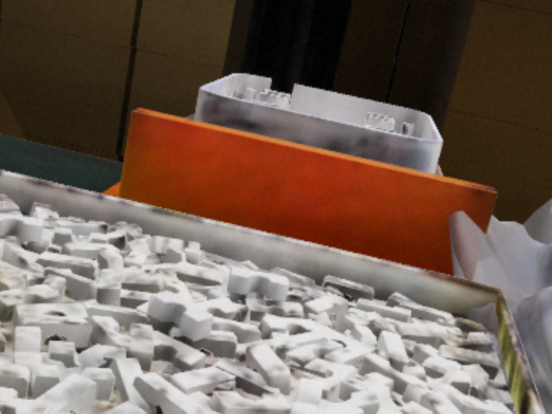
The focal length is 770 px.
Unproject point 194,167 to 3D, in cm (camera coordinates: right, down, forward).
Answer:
(-3.1, -1.5, 29.2)

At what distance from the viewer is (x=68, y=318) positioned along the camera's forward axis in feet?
0.60

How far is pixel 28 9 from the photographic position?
1890 millimetres

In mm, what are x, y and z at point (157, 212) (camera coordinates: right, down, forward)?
(-41, 2, 263)

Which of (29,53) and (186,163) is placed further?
(29,53)

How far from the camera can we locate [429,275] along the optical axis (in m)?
0.26

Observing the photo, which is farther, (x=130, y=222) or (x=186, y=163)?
(x=186, y=163)

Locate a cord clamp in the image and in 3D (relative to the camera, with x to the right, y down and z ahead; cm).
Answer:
(273, 286), at (-0.1, 2.3, 21.8)

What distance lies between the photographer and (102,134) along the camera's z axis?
1.93m

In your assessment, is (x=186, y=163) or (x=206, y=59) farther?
(x=206, y=59)

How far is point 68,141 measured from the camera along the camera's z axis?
6.394ft

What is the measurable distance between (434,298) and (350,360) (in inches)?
2.68

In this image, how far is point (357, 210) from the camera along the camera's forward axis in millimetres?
287

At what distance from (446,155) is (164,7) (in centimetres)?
78.9

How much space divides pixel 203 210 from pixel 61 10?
5.672ft

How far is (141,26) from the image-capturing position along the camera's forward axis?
1.86m

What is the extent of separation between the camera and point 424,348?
0.22 meters

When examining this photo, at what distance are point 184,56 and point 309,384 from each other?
174.6 centimetres
